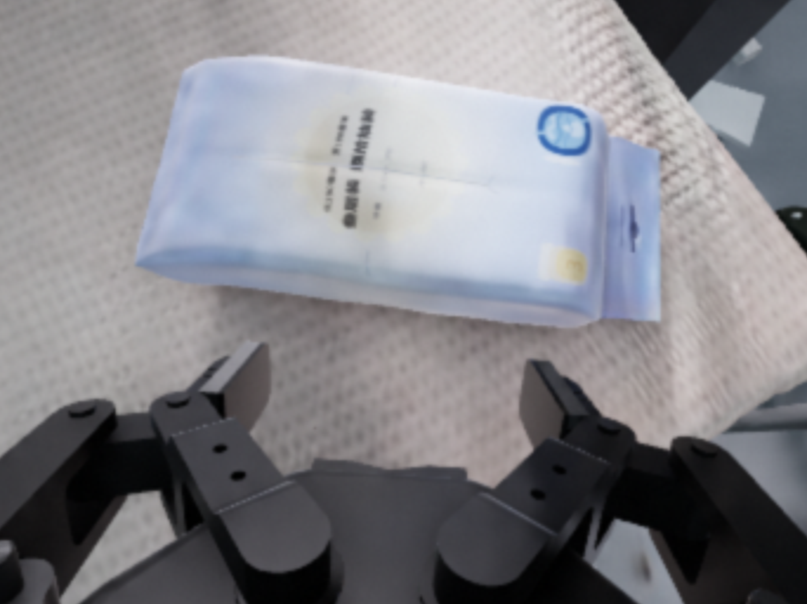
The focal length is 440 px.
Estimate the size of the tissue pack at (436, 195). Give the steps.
True span ≈ 26.6 cm
Opposite edges: (160, 161), (660, 223)
Apparent span = √((660 - 160)² + (223 - 161)²) = 504 px
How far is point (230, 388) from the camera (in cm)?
11.5
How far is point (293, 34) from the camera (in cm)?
29.4
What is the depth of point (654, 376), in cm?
25.3
